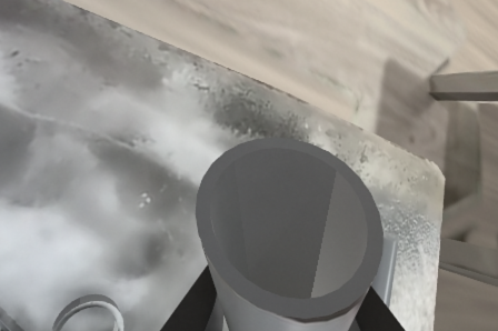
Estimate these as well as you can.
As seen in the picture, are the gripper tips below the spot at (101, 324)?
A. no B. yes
A
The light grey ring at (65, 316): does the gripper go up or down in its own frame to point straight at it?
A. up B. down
B
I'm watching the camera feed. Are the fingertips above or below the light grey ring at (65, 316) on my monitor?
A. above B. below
A
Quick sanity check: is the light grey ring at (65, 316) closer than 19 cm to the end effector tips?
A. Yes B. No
A
